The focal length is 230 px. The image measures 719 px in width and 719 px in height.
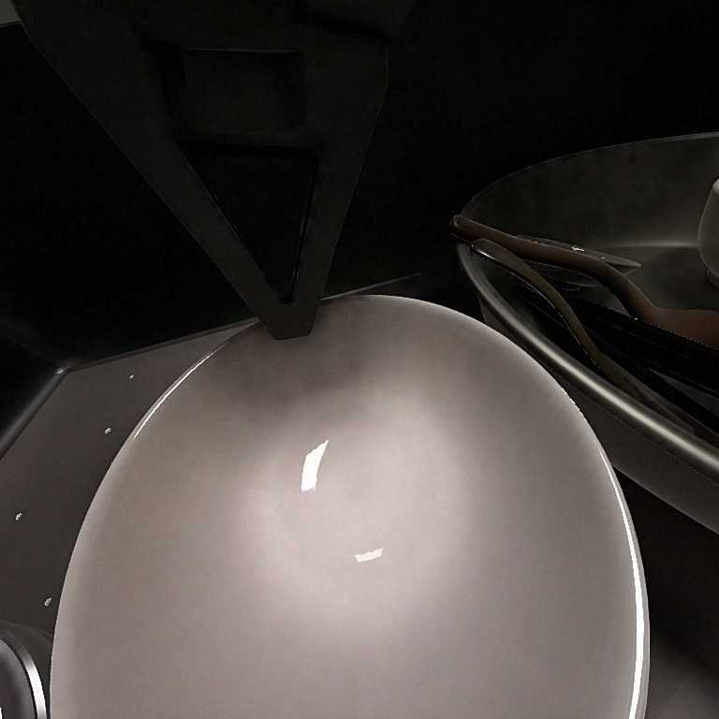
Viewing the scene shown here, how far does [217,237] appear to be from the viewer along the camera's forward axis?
66 millimetres

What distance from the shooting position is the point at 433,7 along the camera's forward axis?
0.414 ft

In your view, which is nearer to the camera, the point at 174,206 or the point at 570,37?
the point at 174,206

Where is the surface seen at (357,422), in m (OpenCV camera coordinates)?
(-0.001, 0.029, 0.106)

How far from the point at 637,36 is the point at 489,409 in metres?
0.28

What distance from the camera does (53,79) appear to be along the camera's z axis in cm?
11.4

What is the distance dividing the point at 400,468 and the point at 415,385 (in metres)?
0.03

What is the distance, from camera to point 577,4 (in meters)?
0.14

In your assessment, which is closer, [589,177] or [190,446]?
[190,446]

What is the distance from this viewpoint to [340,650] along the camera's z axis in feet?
0.18

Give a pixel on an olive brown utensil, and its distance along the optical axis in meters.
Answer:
[478,244], 0.111 meters

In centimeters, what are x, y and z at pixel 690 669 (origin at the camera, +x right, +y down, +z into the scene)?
(10.1, 9.5, 7.2)

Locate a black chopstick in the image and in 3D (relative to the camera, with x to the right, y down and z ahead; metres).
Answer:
[707,374], at (0.129, 0.005, 0.087)

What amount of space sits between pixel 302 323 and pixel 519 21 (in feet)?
0.72

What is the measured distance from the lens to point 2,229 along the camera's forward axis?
0.477 ft

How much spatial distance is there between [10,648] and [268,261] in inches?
8.05

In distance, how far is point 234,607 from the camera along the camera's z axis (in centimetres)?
5.8

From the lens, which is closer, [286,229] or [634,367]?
[634,367]

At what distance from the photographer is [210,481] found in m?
0.08
